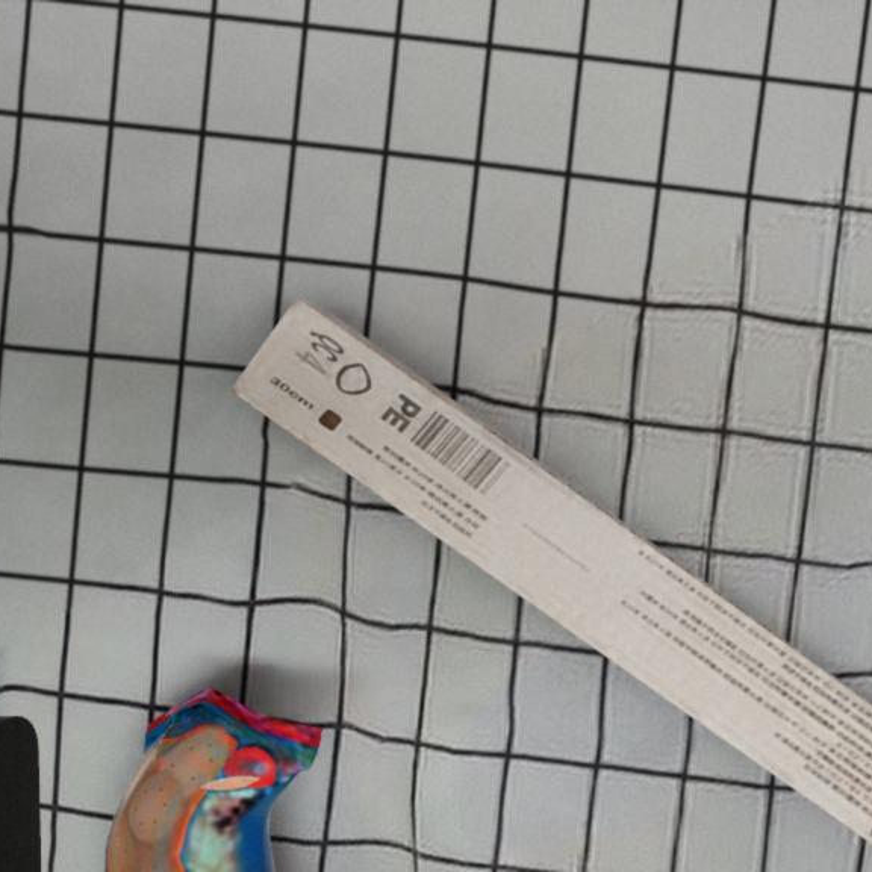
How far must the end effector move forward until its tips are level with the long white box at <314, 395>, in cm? 18.6 centimeters
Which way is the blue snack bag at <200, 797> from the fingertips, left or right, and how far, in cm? left: 9.7 centimeters
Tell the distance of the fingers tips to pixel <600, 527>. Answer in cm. 19.1 centimeters
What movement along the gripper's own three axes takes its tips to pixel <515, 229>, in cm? right: 1.8 centimeters; up: 11.3 centimeters; forward: 22.7 centimeters
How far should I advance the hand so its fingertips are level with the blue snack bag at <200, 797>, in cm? 17.9 centimeters
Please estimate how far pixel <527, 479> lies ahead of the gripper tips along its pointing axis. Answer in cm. 18.5 centimeters
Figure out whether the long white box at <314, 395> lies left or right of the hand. left
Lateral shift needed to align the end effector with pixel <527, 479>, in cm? right: 2.0 centimeters
